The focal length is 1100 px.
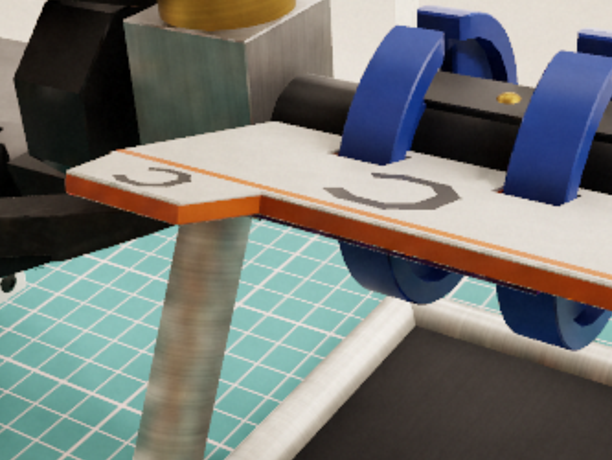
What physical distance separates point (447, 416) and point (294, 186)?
0.122 metres

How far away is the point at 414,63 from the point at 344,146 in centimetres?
1.6

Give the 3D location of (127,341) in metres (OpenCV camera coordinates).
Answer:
(-0.048, 0.030, 0.295)

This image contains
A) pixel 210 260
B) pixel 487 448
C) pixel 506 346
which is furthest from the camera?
pixel 506 346

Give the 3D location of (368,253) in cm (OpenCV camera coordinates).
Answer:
(0.9, 0.3, 16.6)

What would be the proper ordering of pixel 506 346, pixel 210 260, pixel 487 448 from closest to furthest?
1. pixel 210 260
2. pixel 487 448
3. pixel 506 346

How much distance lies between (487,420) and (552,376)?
22mm

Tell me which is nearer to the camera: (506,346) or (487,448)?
(487,448)

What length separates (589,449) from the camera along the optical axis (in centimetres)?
23.4

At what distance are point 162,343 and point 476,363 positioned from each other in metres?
0.092

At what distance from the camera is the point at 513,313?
0.158m

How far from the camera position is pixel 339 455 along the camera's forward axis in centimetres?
23.7

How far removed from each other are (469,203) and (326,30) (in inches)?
2.58

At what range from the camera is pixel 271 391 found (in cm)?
27.3

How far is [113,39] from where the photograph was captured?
0.643ft

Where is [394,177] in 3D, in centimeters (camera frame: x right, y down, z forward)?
(1.2, -0.7, 14.9)

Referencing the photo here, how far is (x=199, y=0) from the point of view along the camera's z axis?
0.177 m

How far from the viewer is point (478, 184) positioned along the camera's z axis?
15.0cm

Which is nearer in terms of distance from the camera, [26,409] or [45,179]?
[45,179]

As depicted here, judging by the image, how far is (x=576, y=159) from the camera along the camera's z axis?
0.145 m

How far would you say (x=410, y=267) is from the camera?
0.179 meters
